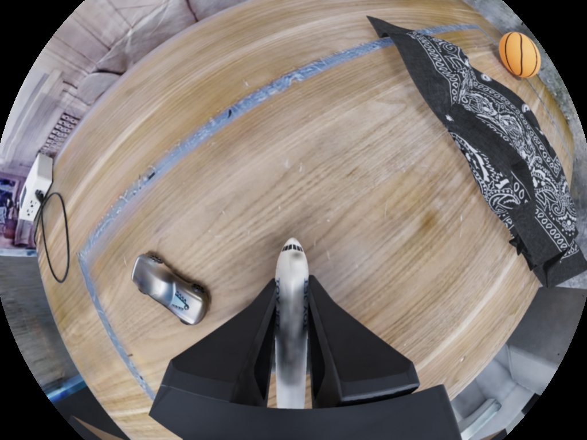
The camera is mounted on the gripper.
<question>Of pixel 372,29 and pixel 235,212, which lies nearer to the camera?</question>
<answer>Pixel 235,212</answer>
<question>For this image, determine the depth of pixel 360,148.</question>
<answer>~19.0 cm</answer>
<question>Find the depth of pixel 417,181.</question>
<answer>~18.4 cm</answer>
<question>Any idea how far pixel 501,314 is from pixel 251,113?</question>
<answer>~40.4 cm</answer>
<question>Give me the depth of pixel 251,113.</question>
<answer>~19.9 cm</answer>
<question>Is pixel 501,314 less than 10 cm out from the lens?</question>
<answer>No</answer>
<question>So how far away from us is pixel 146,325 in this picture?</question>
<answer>~17.6 cm</answer>
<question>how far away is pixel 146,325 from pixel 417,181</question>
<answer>~33.3 cm</answer>
